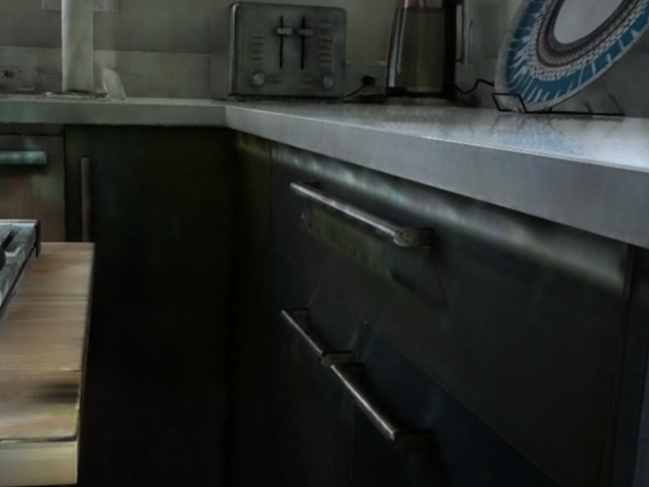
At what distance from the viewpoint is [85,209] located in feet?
4.527

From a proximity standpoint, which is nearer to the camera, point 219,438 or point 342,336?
point 342,336

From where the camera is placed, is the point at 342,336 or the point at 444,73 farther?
the point at 444,73

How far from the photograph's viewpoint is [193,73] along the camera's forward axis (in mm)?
2030

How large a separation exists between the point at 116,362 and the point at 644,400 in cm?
117.8

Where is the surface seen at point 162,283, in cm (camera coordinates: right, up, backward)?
(-28.1, -6.9, -147.1)

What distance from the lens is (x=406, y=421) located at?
28.28 inches

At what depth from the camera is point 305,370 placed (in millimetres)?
1033

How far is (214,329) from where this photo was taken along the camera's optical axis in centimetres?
151.3

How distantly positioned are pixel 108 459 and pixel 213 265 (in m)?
0.396

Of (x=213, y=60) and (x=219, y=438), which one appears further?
(x=213, y=60)

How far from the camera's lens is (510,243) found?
54.6 centimetres

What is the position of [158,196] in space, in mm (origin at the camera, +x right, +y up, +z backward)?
(-282, 81, -1443)

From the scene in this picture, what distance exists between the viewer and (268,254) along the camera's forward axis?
122.3 cm

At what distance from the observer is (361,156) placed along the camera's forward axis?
0.759 meters

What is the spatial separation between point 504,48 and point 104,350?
0.886 meters

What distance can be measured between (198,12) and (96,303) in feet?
2.856
